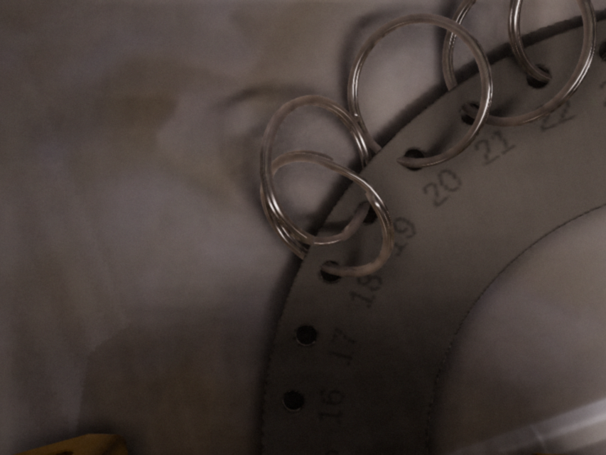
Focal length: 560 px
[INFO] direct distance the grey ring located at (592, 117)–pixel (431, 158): 1 inch
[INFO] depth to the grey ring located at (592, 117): 3 inches
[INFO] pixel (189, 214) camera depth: 4 inches
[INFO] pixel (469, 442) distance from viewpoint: 4 inches
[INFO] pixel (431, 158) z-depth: 3 inches
